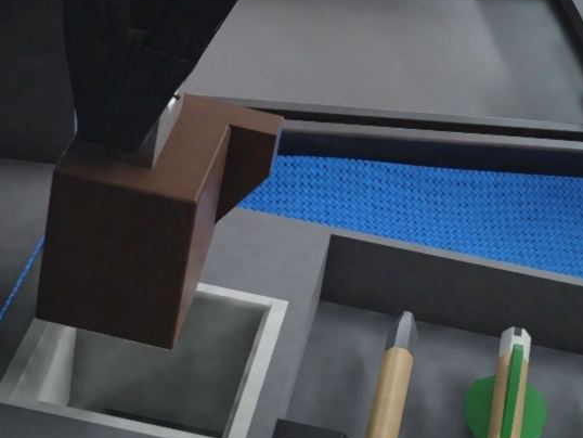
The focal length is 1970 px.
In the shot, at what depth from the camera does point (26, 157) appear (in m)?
0.499

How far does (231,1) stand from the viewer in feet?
1.173

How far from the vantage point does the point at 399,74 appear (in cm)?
68.6

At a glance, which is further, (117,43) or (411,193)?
(411,193)

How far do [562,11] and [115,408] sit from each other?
335mm

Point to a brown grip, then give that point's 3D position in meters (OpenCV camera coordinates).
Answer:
[125,253], at (-0.034, 0.007, 0.399)

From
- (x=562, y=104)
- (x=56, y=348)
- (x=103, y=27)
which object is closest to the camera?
(x=103, y=27)

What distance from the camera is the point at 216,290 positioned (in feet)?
1.525

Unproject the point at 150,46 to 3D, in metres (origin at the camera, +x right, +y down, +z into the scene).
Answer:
(-0.027, -0.033, 0.372)

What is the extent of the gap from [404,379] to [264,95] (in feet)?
0.728

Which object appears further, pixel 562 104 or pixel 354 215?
pixel 562 104

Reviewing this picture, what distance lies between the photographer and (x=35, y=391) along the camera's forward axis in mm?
436

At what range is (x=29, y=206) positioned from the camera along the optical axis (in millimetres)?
479

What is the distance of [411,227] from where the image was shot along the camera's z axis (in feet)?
1.918

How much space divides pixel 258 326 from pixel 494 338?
7.0 cm

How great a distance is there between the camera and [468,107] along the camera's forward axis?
671mm

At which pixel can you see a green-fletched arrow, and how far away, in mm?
(519, 416), 447 mm

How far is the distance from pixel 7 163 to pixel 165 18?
0.139 meters

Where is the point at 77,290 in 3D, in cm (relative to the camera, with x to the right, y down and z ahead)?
(-4.4, 1.5, 40.5)
